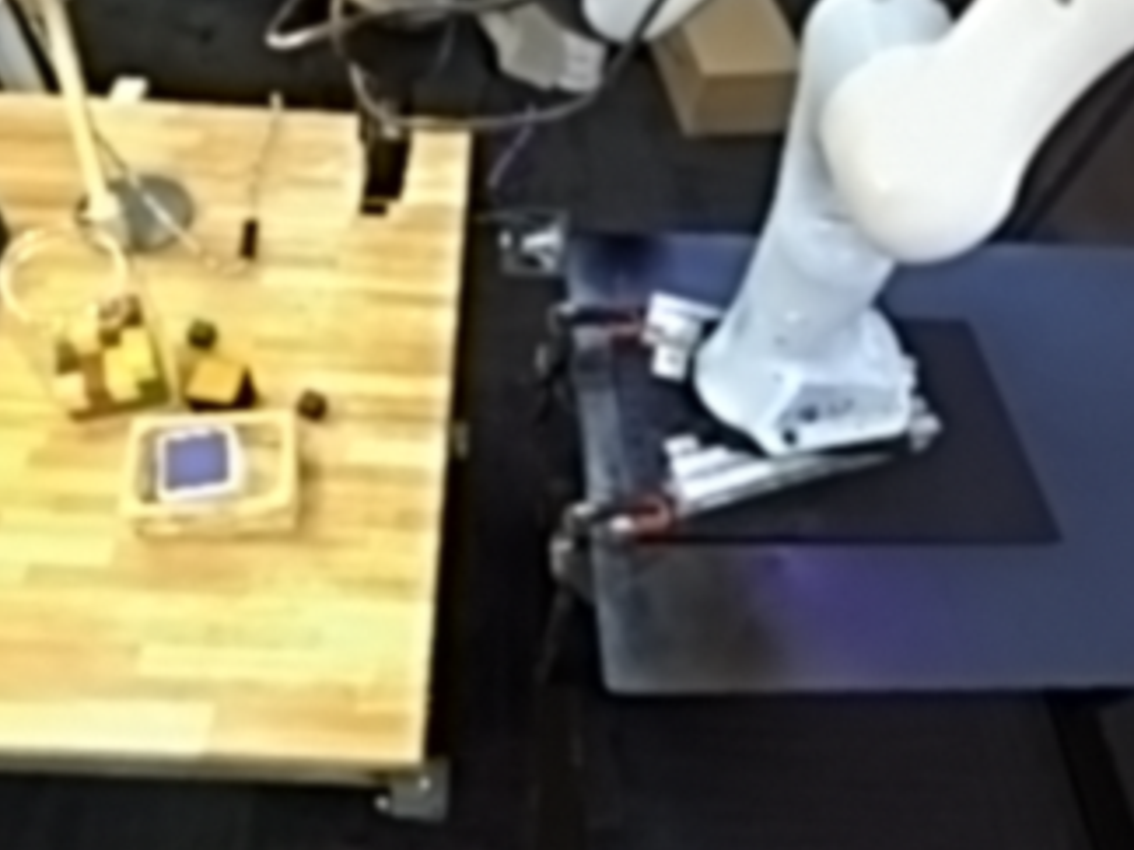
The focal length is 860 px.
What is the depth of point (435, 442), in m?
0.96
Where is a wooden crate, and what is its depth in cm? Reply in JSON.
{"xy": [264, 484], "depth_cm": 91.6}
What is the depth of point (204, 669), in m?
0.81
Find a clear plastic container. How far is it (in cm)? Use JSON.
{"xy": [89, 355], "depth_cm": 85.2}
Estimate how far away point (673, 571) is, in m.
0.86
